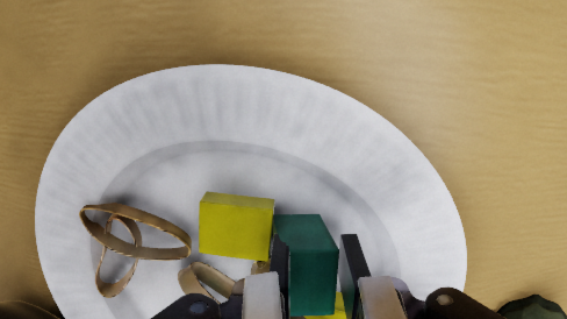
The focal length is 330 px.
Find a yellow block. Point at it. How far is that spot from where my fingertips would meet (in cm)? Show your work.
Where the fingertips would meet: at (316, 254), depth ≈ 13.5 cm
Yellow block: at (243, 239), depth ≈ 13.9 cm
Forward = object depth - fingertip depth = 13.9 - 13.5 = 0.4 cm
Right of the fingertips ≈ -3.1 cm
Down from the fingertips ≈ -0.5 cm
Straight-line distance = √(forward² + right² + down²) = √(0.4² + (-3.1)² + (-0.5)²) = 3.2 cm
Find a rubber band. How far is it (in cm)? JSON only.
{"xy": [122, 246], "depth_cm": 13.5}
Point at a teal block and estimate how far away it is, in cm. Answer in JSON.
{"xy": [306, 250], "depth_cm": 11.9}
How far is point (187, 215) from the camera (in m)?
0.15
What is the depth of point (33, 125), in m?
0.14
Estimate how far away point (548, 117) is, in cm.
14.3
